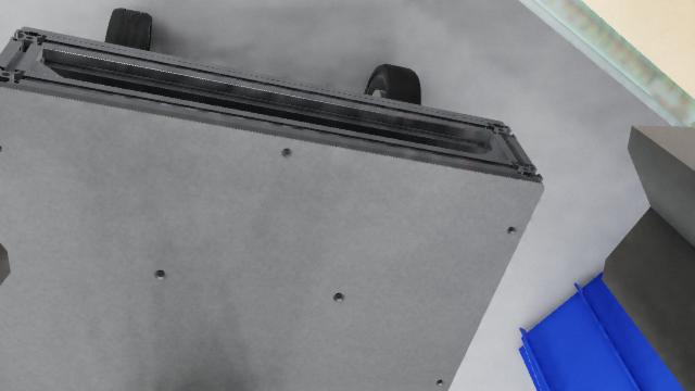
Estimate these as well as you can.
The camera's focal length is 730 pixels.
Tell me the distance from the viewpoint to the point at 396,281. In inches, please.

30.6 inches.

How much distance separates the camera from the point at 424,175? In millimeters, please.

706 millimeters.

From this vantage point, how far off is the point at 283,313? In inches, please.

30.7 inches.

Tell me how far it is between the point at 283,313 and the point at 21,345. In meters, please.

0.276 meters.

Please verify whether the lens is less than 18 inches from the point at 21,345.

No.

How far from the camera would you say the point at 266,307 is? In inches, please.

30.5 inches.

